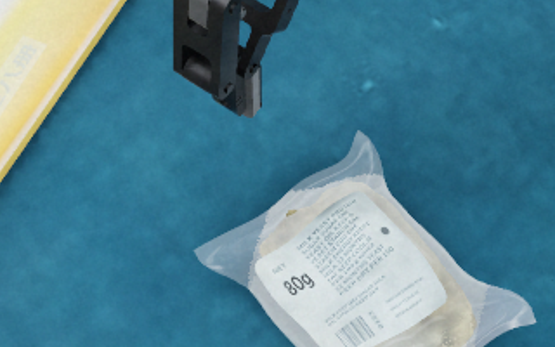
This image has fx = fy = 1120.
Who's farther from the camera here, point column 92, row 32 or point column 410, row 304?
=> point column 92, row 32
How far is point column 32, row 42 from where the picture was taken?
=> roughly 0.644 metres
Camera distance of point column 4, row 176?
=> roughly 0.614 metres
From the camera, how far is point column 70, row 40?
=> roughly 0.646 metres
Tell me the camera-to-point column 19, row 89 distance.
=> roughly 0.630 metres
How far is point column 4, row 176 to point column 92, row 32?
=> roughly 0.098 metres
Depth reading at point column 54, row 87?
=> roughly 0.632 metres
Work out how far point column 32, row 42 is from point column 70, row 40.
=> roughly 0.021 metres
